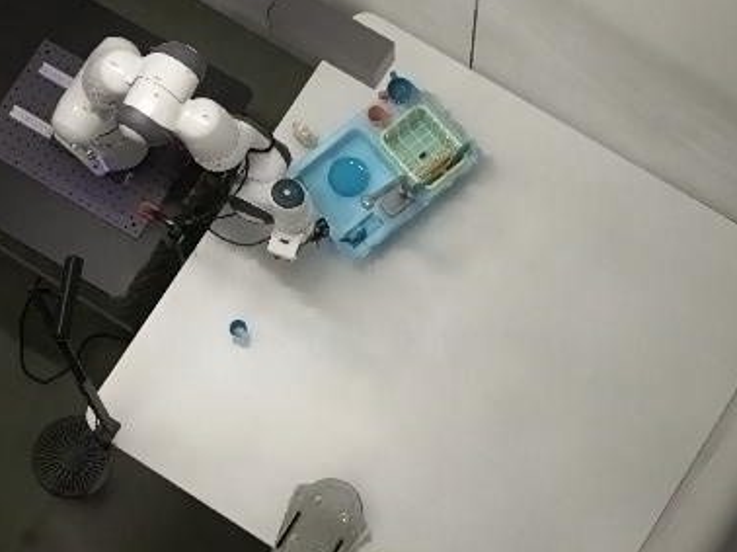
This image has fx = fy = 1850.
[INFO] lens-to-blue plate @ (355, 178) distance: 4.32 meters.
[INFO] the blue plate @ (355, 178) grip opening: 0.10 meters.
